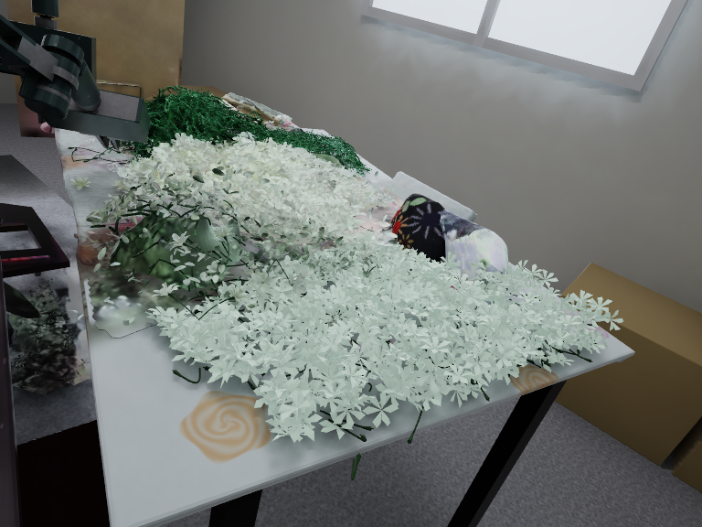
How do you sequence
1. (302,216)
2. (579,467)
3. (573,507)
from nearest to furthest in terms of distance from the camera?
(302,216)
(573,507)
(579,467)

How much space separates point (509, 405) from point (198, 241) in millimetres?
1549

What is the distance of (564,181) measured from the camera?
7.147 feet

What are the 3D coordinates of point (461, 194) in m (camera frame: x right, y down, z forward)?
(0.603, -0.378, 2.519)

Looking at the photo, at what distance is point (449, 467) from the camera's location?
1.494m

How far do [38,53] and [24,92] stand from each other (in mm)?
49

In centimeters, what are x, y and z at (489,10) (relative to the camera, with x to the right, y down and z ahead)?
(64.9, -118.4, 215.5)

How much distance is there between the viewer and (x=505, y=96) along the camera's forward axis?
2.245 m

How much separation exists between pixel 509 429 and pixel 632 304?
126.4cm

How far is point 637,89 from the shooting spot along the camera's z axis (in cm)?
188.1

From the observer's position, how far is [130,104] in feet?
2.393

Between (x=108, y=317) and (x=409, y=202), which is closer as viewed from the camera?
(x=108, y=317)

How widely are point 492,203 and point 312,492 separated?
170.6 centimetres

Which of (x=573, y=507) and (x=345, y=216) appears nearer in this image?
(x=345, y=216)

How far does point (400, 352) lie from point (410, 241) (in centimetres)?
40.5

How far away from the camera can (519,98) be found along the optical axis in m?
2.208

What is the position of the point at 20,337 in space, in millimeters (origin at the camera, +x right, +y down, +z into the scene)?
(-1079, 240, 1503)

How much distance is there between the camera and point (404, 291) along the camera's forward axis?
24.98 inches

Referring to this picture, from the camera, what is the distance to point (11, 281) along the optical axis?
1771mm

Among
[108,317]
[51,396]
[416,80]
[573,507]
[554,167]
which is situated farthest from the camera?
[416,80]

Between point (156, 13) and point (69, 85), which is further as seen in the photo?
point (156, 13)

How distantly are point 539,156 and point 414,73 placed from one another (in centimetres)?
82.1

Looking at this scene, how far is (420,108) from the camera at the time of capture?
8.325 feet
